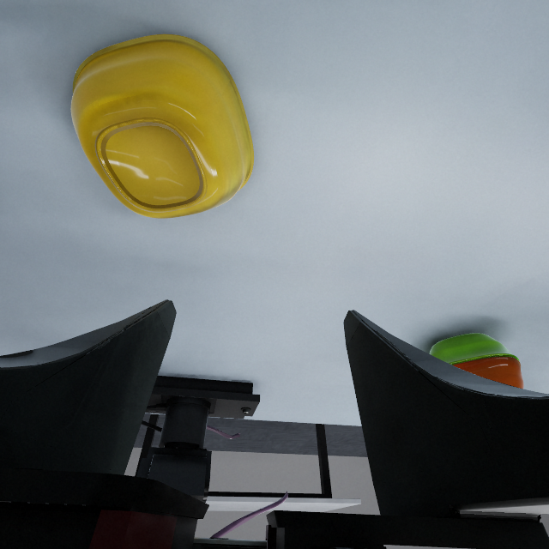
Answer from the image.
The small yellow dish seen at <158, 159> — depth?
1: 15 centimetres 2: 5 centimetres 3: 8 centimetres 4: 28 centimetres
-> 1: 15 centimetres
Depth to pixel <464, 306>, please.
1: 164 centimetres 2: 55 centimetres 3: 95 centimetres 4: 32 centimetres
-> 4: 32 centimetres
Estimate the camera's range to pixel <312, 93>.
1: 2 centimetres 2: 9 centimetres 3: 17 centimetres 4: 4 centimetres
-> 3: 17 centimetres
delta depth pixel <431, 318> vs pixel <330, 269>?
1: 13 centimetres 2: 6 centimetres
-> 2: 6 centimetres
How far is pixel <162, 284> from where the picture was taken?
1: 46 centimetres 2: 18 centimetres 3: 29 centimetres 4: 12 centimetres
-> 3: 29 centimetres
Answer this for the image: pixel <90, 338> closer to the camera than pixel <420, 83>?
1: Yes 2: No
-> 1: Yes
